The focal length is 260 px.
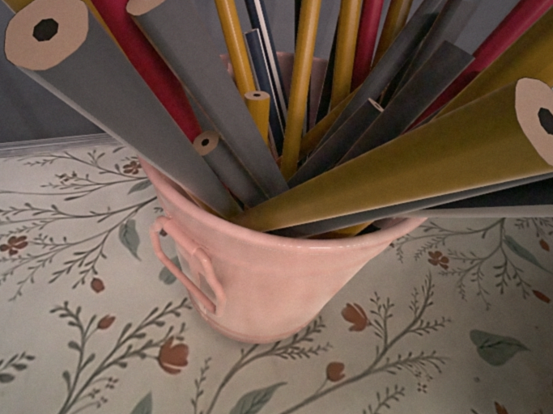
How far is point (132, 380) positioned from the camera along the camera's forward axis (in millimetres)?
126

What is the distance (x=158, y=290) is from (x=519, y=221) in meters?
0.283

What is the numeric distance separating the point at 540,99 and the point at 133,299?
175 mm

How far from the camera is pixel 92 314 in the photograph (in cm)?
13.7

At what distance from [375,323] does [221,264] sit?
0.129m

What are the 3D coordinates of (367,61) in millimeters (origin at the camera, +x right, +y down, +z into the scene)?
(31, -55, 98)

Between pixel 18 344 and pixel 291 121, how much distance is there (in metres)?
0.177

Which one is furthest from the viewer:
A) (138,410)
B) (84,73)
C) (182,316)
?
(182,316)

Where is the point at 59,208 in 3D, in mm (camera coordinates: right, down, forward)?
(-161, 0, 169)

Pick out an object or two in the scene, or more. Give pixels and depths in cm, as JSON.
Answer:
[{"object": "pink pencil cup", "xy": [242, 294], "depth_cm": 8.8}]

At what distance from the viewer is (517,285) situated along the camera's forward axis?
0.203 m

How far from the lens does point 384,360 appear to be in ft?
0.516

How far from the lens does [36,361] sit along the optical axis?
12.1cm

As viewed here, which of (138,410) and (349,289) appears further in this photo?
(349,289)

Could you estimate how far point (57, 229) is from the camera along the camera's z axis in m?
0.160

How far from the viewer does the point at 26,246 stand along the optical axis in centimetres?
15.0

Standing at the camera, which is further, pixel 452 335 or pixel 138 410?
pixel 452 335

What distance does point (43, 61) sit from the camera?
0.052 feet
